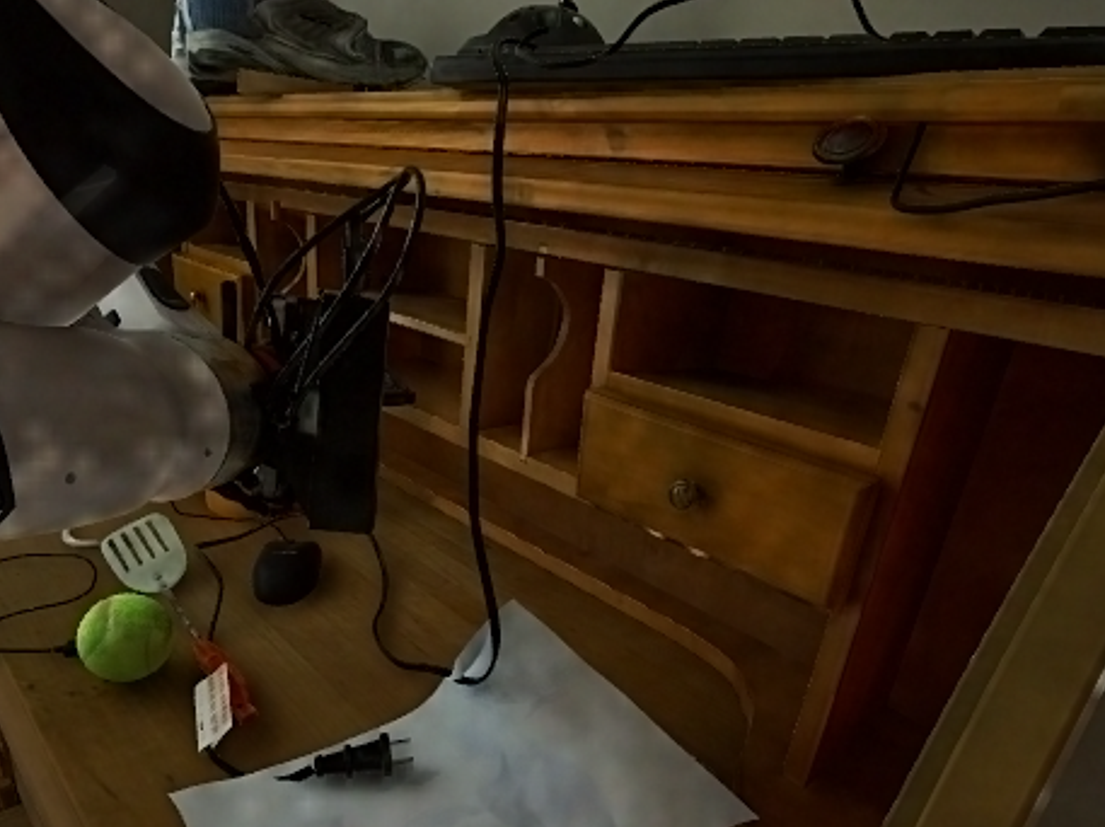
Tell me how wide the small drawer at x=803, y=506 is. Approximately 0.082 m.
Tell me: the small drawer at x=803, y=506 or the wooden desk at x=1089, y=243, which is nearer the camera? The wooden desk.
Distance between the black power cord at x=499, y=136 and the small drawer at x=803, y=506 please Approximately 0.292 m.
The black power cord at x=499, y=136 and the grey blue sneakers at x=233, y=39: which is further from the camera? The grey blue sneakers.
